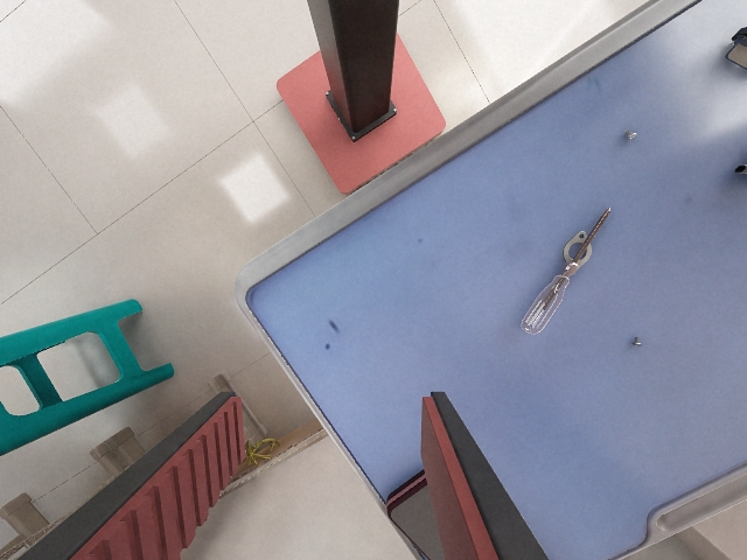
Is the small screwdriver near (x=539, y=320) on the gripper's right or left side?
right

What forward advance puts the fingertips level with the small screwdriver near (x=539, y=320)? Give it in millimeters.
87 mm

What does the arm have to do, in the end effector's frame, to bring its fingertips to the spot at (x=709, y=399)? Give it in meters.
right: 0.288 m, down: 0.063 m and forward: 0.099 m

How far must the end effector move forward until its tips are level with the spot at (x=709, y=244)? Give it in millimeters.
100 mm

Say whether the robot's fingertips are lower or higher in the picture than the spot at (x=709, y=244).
lower

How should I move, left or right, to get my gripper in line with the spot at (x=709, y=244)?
right

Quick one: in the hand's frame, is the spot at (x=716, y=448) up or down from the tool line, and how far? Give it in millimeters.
down: 107 mm

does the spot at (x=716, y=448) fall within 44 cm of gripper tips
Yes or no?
yes

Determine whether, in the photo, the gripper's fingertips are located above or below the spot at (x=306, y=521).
above

